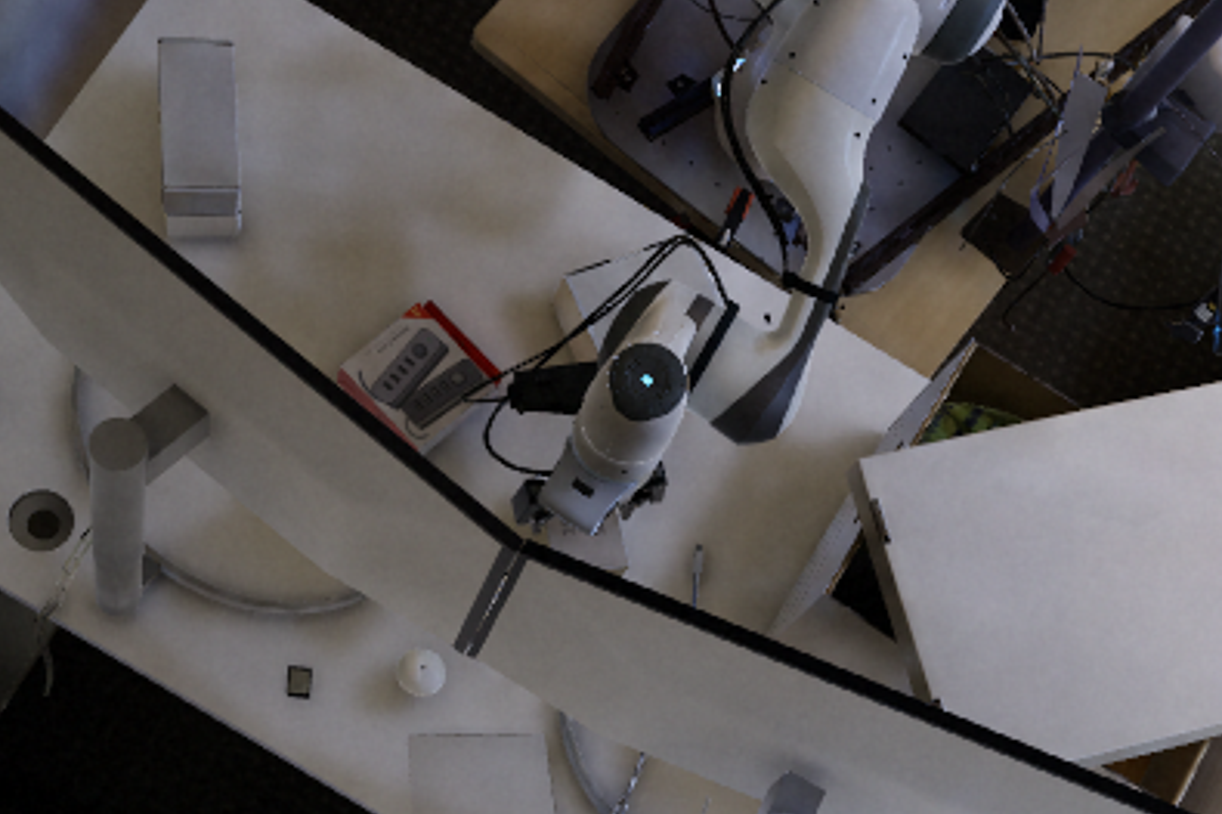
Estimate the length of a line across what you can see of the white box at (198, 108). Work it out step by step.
Physical size ≈ 18.2 cm
Edges: (196, 37), (201, 213)
Apparent size = √((201 - 196)² + (213 - 37)²) = 176 px
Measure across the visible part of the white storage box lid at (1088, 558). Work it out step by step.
Physical size ≈ 33.3 cm
Edges: (1050, 418), (1142, 755)
Apparent size = √((1142 - 1050)² + (755 - 418)²) = 349 px
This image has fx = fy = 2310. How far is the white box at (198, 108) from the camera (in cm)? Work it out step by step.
Depth = focal length · physical size / apparent size = 2310 · 18.2 / 176 = 238.9 cm
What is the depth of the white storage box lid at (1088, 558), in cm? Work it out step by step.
Depth = focal length · physical size / apparent size = 2310 · 33.3 / 349 = 220.4 cm
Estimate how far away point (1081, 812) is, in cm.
188.2
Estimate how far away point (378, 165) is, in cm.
248.1
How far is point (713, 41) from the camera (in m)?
2.794
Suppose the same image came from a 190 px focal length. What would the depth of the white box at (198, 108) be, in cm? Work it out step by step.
Depth = focal length · physical size / apparent size = 190 · 18.2 / 176 = 19.6 cm
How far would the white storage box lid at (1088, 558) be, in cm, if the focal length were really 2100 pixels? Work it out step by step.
Depth = focal length · physical size / apparent size = 2100 · 33.3 / 349 = 200.4 cm
